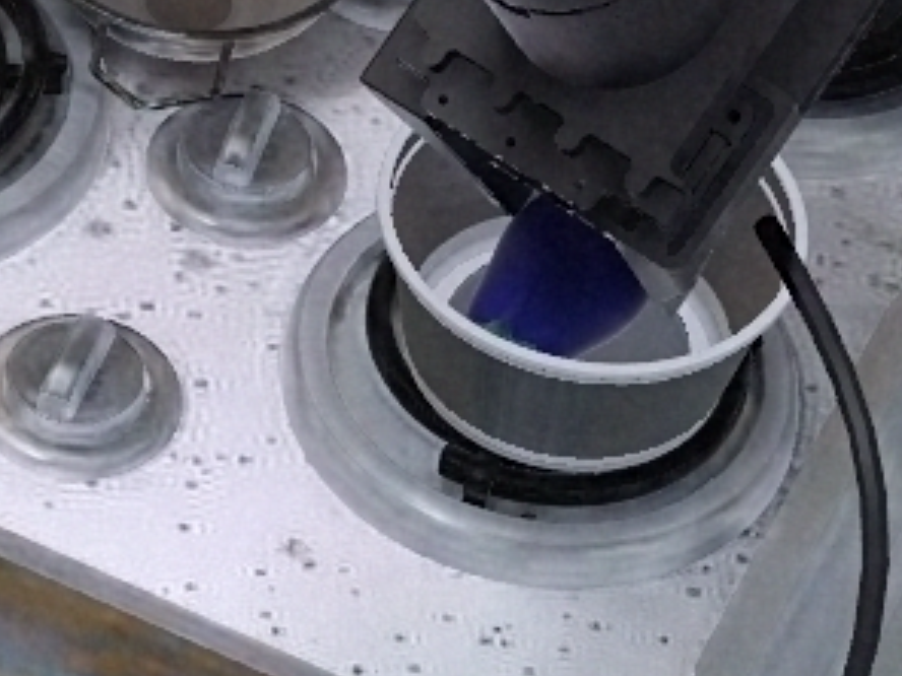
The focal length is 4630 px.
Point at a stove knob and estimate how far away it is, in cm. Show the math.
Location: (50, 385)
Edge pixels: (6, 400), (142, 363)
Size in pixels = √((142 − 6)² + (400 − 363)²) = 141 px
Physical size ≈ 3.6 cm
Depth = focal length × physical size / size in pixels = 4630 × 3.6 / 141 = 118.2 cm
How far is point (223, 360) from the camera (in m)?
1.199
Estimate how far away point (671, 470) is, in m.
1.166
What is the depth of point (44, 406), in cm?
116.4
